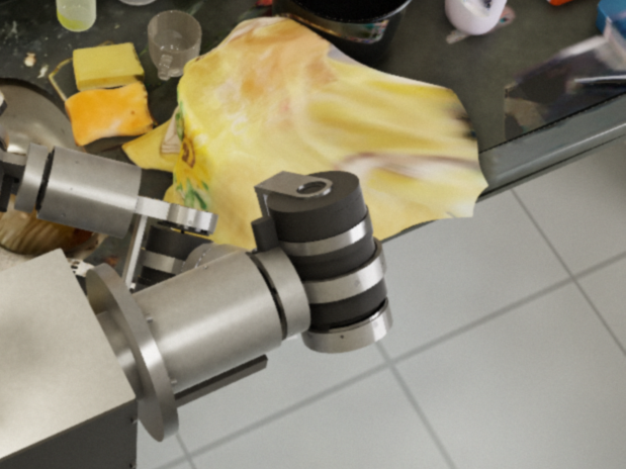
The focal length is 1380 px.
Q: 0.5 ft wide hole, the orange sponge pass or not
[A] No
[B] Yes
A: [B]
Q: What's your best estimate of how long the orange sponge is?
[A] 0.7 ft
[B] 0.4 ft
[C] 0.2 ft
A: [B]
Q: What is the depth value of the small clear cup?
[A] 1.4 ft
[B] 3.1 ft
[C] 6.6 ft
[D] 0.7 ft
A: [C]
